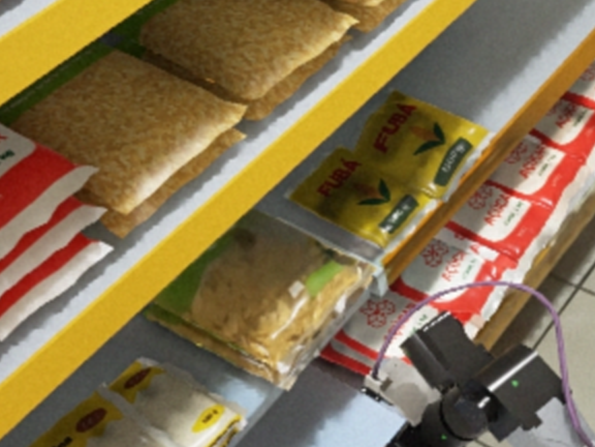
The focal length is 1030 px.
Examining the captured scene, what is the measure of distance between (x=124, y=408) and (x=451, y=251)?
71.0 centimetres

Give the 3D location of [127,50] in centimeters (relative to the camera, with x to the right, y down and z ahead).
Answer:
(-20.2, -20.4, 122.3)

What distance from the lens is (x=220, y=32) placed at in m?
1.17

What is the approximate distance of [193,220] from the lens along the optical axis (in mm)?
1057

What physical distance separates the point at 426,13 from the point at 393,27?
54 mm

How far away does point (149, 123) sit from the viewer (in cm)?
105.6

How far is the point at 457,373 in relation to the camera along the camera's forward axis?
1029 mm

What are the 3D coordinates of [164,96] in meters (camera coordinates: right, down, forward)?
(-0.140, -0.133, 1.086)

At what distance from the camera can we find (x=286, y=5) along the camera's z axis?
1.20 meters

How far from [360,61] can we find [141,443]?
51.9cm

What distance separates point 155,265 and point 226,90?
9.32 inches

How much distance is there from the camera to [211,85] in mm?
1161

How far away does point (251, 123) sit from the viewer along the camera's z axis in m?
1.16

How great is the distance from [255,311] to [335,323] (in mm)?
119

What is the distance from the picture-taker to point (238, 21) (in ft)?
3.86

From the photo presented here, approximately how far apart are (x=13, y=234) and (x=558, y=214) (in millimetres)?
1155

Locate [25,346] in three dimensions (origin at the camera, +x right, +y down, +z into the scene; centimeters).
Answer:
(-25.1, 11.3, 94.9)

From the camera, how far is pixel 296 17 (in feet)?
3.86
